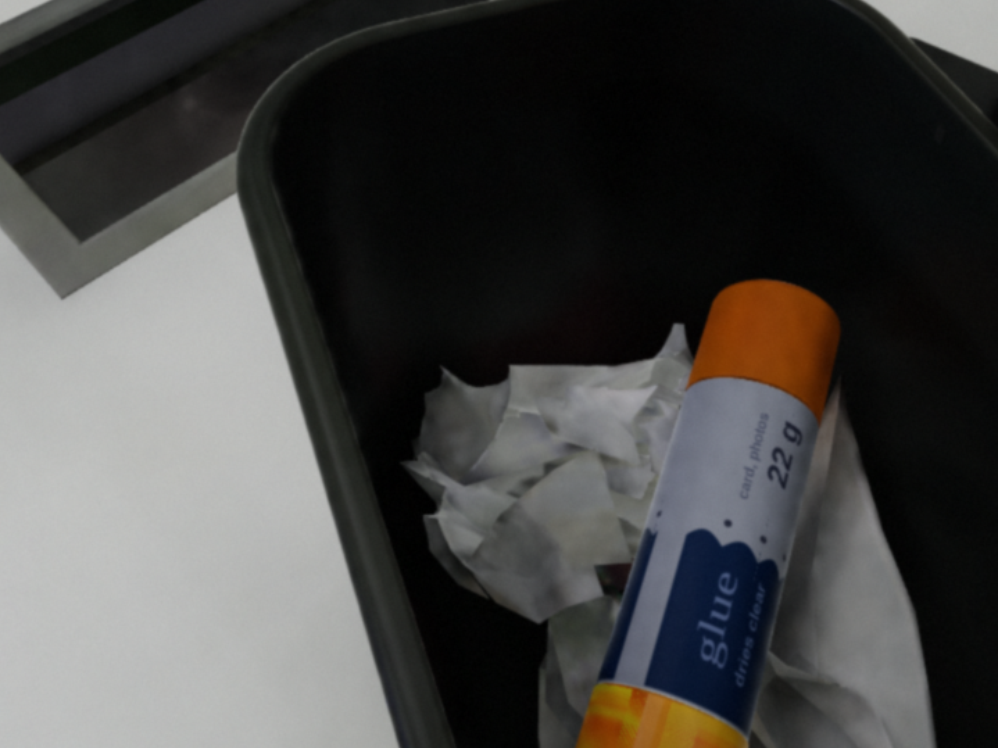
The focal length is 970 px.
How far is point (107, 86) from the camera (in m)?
0.66
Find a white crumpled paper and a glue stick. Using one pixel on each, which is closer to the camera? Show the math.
White crumpled paper: pixel (598, 436), depth ~ 22.3 cm
Glue stick: pixel (705, 528), depth ~ 17.3 cm
Compare the depths: 17.3 < 22.3
Answer: glue stick
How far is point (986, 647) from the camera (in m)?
0.20
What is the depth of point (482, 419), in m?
0.23
